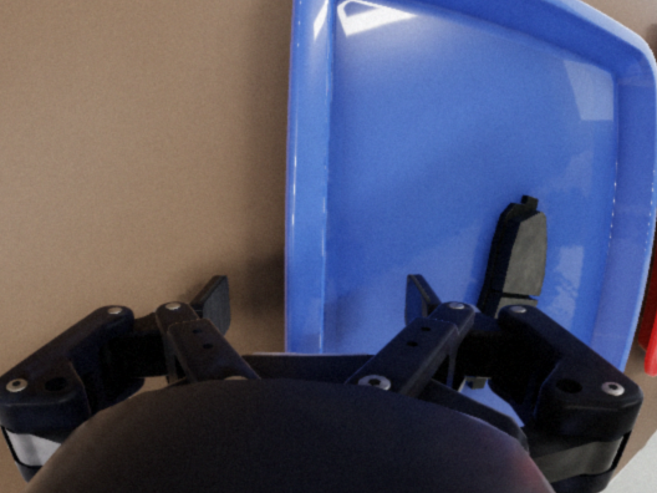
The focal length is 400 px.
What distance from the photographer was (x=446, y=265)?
0.20 m

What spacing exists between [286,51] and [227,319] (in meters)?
0.12

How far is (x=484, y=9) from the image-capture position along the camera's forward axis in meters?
0.17

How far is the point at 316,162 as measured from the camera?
137mm

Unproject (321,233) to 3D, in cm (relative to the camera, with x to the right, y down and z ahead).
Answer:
(-0.2, -0.5, 14.4)

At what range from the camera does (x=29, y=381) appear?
6.6 centimetres

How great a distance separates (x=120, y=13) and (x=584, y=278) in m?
0.31

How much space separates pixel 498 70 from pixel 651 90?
0.442 feet

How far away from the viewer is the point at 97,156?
14.1 cm

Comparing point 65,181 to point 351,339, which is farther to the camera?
point 351,339

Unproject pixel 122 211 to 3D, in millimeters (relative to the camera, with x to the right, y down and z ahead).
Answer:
(-85, -14, 150)

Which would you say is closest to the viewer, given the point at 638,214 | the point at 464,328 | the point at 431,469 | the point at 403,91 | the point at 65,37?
the point at 431,469

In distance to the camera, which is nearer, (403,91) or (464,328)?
(464,328)

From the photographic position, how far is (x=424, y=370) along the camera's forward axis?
2.95 inches

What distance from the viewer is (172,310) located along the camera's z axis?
0.371 ft

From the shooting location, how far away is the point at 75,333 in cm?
9.2

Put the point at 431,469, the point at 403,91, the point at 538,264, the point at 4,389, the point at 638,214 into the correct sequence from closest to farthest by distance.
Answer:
the point at 431,469
the point at 4,389
the point at 403,91
the point at 538,264
the point at 638,214

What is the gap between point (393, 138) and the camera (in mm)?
176

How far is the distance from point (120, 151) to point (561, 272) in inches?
10.18

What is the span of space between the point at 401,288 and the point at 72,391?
154 mm

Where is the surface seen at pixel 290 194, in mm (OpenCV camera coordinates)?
(-13, -18, 138)

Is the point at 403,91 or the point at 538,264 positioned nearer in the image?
the point at 403,91
